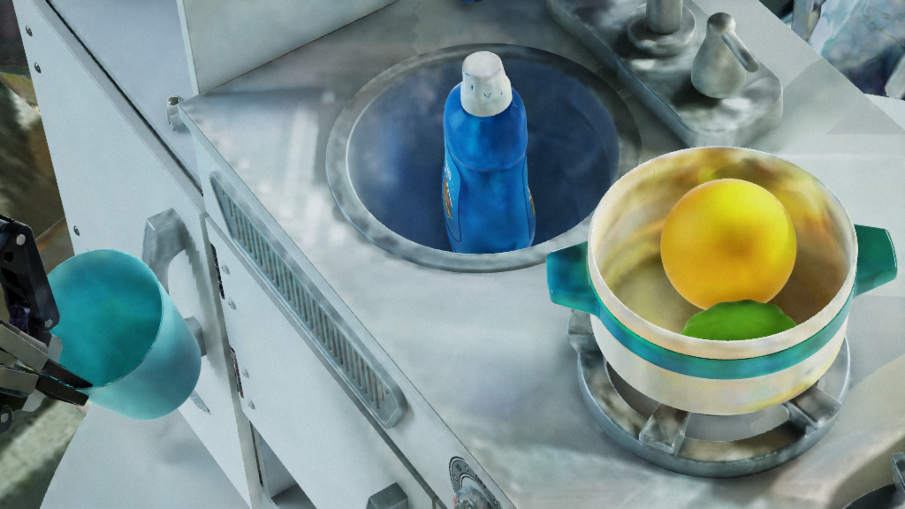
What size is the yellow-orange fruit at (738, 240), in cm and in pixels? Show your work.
Real size ≈ 6.3 cm
Edges: (660, 250), (795, 234)
Apparent size = √((795 - 660)² + (250 - 234)²) = 136 px
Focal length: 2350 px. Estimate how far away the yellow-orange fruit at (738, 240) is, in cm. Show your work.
Distance = focal length · real size / apparent size = 2350 · 6.3 / 136 = 108.9 cm
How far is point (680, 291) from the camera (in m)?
1.09
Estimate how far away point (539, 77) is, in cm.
127.5
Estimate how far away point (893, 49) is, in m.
2.85
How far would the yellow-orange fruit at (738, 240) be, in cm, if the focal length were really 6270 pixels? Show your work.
Distance = focal length · real size / apparent size = 6270 · 6.3 / 136 = 290.4 cm
